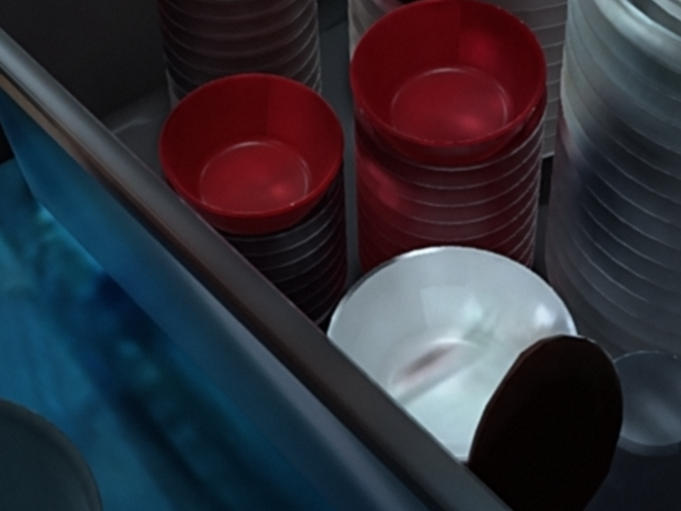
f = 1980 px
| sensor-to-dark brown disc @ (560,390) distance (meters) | 0.709 |
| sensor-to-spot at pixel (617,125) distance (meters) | 0.785 |
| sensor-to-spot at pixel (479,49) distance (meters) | 0.888 |
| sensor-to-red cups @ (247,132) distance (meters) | 0.917 |
